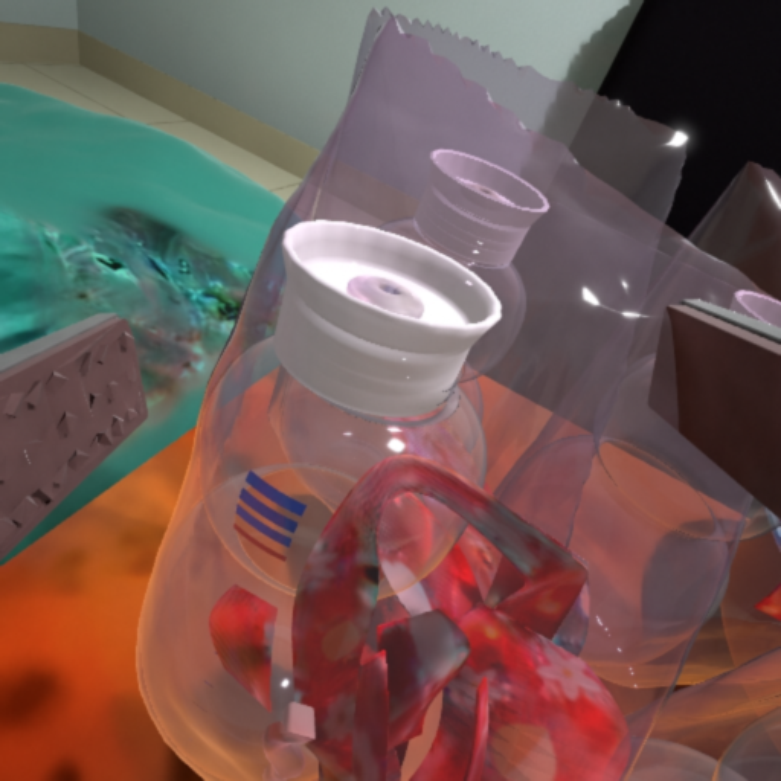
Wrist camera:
Operator: How far from the camera would you say the spot at x=176, y=298 is?
Robot: 42.3 cm
Operator: how much further does the gripper need to advance to be level with the spot at x=128, y=282
Robot: 32.6 cm
Operator: From the tips of the fingers, how far forward along the approach axis is the spot at x=170, y=350?
Robot: 29.6 cm
